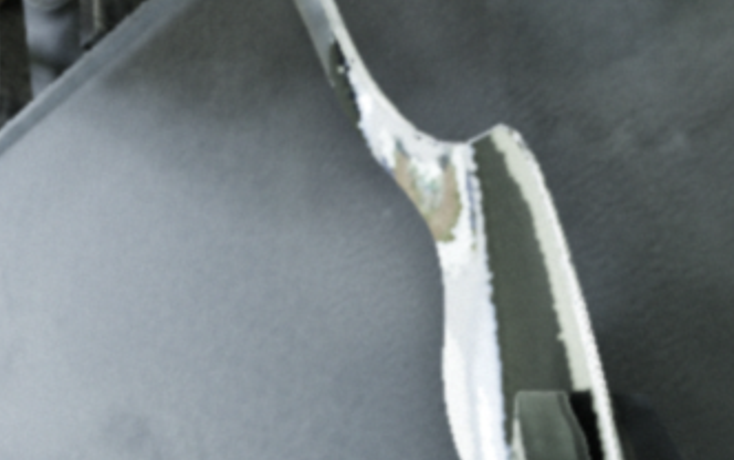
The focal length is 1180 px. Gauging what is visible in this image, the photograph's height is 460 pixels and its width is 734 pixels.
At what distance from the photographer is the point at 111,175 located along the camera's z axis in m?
0.347

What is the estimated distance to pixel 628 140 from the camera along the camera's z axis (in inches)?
8.57

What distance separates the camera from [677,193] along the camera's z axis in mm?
207

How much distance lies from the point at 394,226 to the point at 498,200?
0.075 meters

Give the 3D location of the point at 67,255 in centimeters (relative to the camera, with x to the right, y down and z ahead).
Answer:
(-8.9, 0.8, 35.4)

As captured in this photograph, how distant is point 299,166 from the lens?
0.937 feet

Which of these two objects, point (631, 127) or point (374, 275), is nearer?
point (631, 127)

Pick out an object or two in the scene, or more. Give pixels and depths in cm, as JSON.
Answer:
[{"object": "silver utensil", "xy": [542, 312], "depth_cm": 17.4}]

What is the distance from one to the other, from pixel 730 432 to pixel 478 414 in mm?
42

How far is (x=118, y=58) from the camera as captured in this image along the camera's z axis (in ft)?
1.189

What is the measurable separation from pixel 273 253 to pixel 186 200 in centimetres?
4.3

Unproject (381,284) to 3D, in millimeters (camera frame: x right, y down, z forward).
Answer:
(3, 12, 255)

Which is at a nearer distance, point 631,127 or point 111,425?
point 631,127

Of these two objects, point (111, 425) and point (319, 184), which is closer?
point (319, 184)

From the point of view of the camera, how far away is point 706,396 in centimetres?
19.3

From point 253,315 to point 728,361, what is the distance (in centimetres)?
12.6

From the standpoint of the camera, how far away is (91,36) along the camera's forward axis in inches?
14.52

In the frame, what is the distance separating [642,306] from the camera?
207 millimetres
